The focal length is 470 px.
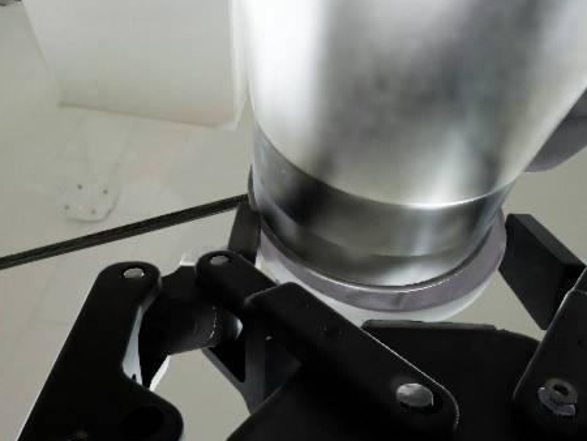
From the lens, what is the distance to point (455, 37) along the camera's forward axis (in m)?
0.072

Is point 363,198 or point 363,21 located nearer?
point 363,21

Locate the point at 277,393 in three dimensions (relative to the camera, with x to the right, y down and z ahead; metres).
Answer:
(-0.003, 0.030, 0.083)

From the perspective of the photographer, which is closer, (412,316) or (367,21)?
(367,21)

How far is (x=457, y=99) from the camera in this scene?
0.266 ft

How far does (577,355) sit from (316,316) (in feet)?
0.155

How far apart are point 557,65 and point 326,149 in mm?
45

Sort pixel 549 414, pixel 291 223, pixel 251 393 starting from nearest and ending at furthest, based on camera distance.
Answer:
pixel 549 414 → pixel 251 393 → pixel 291 223

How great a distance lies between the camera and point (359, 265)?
128mm

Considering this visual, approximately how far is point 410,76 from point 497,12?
0.016 metres

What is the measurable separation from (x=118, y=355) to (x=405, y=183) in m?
0.066

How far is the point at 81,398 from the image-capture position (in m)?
0.076

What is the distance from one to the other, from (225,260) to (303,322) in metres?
0.035

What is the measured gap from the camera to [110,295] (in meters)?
0.101

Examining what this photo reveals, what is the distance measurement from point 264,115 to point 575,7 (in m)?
0.066

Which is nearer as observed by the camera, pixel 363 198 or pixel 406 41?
pixel 406 41

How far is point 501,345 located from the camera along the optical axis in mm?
94

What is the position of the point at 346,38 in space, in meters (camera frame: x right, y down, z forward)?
(0.009, -0.030, 0.078)

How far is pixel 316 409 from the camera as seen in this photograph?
78mm

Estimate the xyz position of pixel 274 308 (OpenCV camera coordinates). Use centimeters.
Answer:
(-0.4, 1.7, 9.1)

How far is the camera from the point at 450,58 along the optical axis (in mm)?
75

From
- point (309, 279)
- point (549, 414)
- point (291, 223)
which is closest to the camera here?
point (549, 414)

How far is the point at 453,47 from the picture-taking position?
0.073 metres
